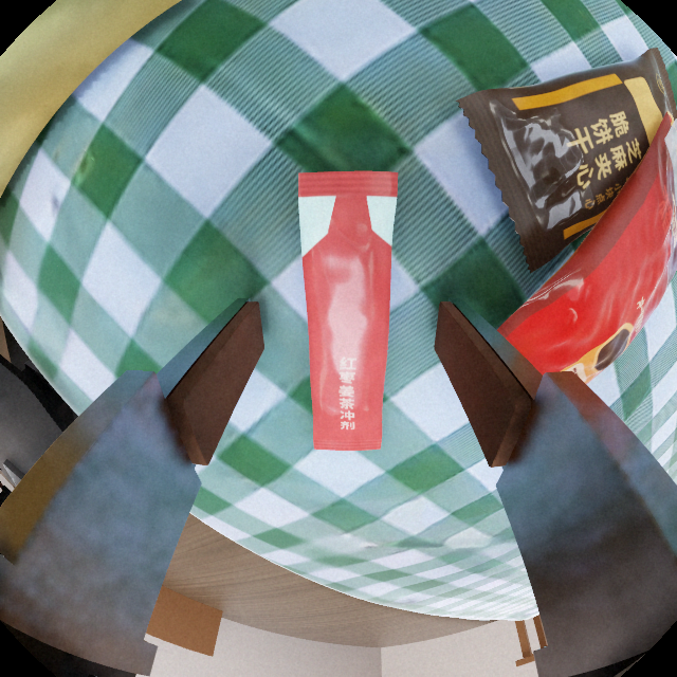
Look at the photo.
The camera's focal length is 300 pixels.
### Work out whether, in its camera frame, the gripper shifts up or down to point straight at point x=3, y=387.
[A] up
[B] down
[B] down

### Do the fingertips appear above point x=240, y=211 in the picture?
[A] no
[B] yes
[A] no

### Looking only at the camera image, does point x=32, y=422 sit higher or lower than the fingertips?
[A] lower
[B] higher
[A] lower

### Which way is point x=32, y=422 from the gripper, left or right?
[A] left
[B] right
[A] left

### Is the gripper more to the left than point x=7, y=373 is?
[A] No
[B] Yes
[A] No

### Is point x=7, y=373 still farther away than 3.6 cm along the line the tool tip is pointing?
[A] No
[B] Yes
[B] Yes

